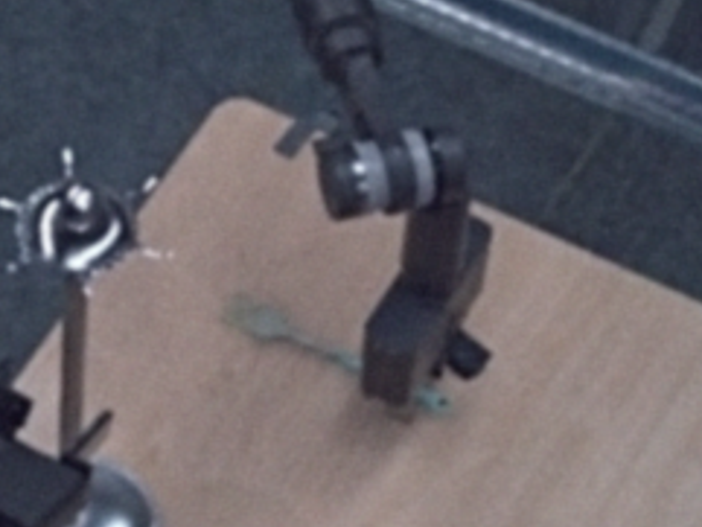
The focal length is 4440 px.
Operator: Compare the depth of the point at column 385, row 179 and the point at column 316, row 109; which is closer to the camera?
Robot: point at column 385, row 179
Operator: What's the depth of the point at column 517, row 333 in this frame? Answer in meters. Digits only.
Robot: 3.57
Operator: Say the depth of the teal handled basting brush at pixel column 254, row 312. Answer in meters. Digits only.
Robot: 3.56
Operator: How far into the scene is the point at column 648, row 251, counting from the camera? Answer in meters. Digits only.
Robot: 4.41
Operator: What depth would a depth sensor at the camera report for the point at column 190, row 315? Answer in meters. Digits only.
Robot: 3.56
